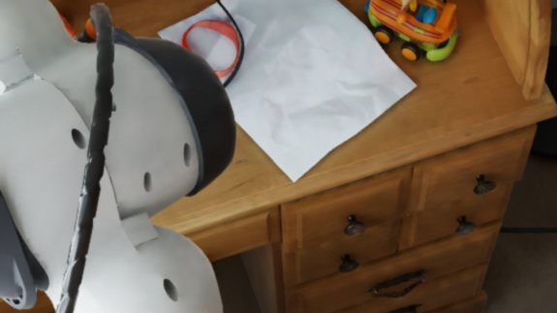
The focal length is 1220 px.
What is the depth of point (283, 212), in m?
1.564
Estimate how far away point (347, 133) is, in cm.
153.2
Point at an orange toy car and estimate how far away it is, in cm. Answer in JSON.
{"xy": [427, 26], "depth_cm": 155.5}
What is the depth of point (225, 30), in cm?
159.3
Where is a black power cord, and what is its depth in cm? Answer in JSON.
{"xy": [239, 60], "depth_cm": 154.7}
